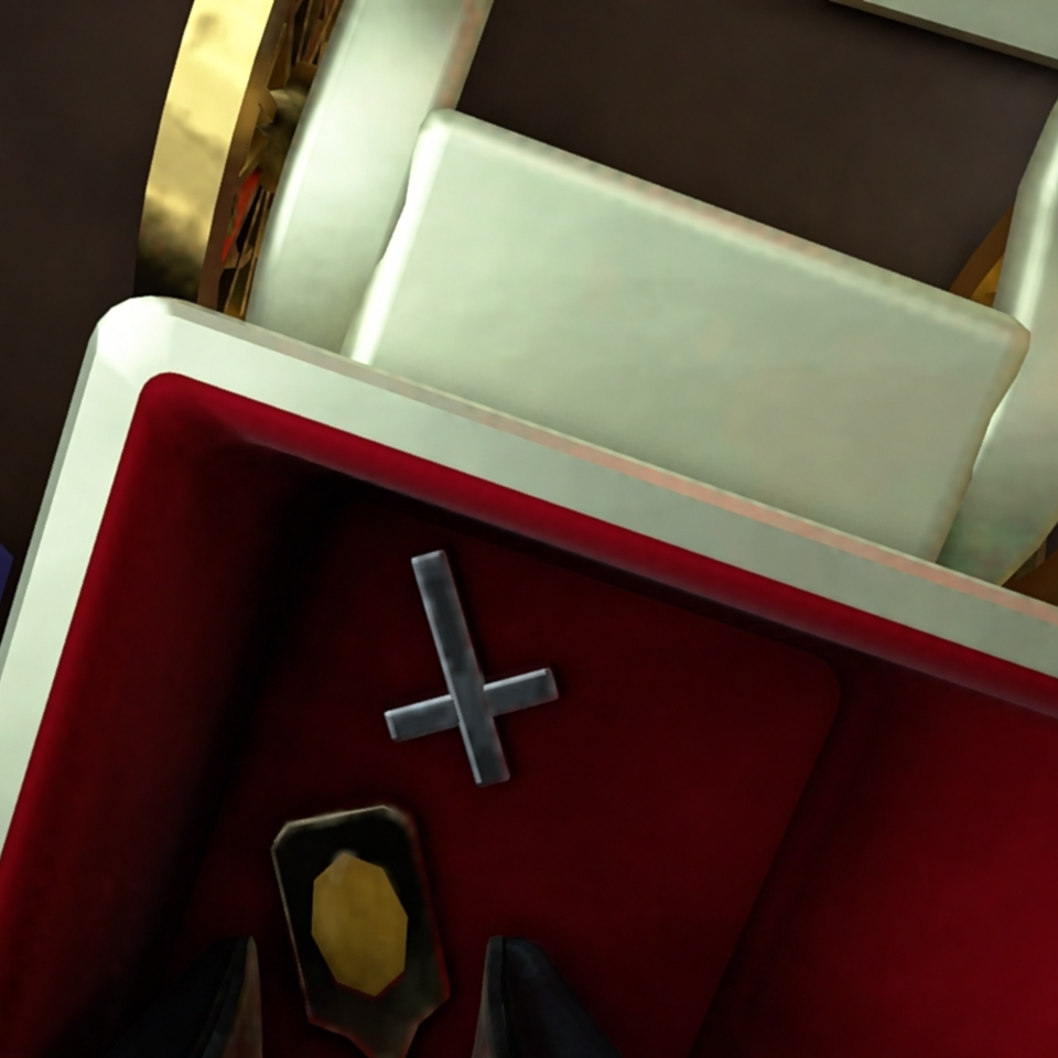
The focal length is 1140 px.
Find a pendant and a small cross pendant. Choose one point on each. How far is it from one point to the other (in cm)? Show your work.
Pendant: at (376, 920), depth ≈ 9.2 cm
Small cross pendant: at (464, 691), depth ≈ 9.0 cm
Difference in the image plane ≈ 2.0 cm
Depth difference = 9.2 − 9.0 = 0.2 cm
Straight-line distance = √(difference in the image plane² + depth difference²) = √(2.0² + 0.2²) = 2.0 cm
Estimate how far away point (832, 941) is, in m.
0.088
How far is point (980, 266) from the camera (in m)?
0.126
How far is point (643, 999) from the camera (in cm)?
9.8
